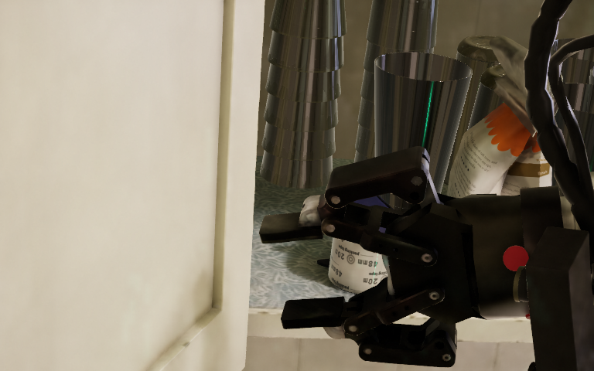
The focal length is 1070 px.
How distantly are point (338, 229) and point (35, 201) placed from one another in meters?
0.194

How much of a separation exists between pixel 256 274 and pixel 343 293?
71 millimetres

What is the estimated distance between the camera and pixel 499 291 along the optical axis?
1.930ft

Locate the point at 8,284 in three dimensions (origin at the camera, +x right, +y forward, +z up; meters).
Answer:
(-0.129, 0.475, -0.044)

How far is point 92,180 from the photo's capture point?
0.523 m

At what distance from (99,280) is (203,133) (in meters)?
0.120

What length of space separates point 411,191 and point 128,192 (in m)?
0.155

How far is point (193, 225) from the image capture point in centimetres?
64.3

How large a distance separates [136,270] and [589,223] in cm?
24.2

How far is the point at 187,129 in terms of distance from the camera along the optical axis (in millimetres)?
608

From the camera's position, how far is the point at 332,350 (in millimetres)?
1146

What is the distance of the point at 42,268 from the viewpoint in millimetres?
498

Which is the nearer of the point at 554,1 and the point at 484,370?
the point at 554,1

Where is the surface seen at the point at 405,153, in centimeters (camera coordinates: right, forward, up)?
(6.2, 60.4, 1.8)

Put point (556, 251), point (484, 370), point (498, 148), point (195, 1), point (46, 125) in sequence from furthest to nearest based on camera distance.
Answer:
1. point (484, 370)
2. point (498, 148)
3. point (195, 1)
4. point (556, 251)
5. point (46, 125)

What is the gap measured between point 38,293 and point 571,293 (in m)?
0.251

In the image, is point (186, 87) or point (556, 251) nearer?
point (556, 251)

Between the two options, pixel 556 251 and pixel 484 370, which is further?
pixel 484 370

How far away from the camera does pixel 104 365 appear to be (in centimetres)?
57.6

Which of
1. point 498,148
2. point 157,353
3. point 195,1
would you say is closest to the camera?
point 195,1

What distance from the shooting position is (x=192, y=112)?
24.01 inches

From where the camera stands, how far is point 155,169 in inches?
22.91

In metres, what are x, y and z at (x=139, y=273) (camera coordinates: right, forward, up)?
(-0.087, 0.591, -0.049)
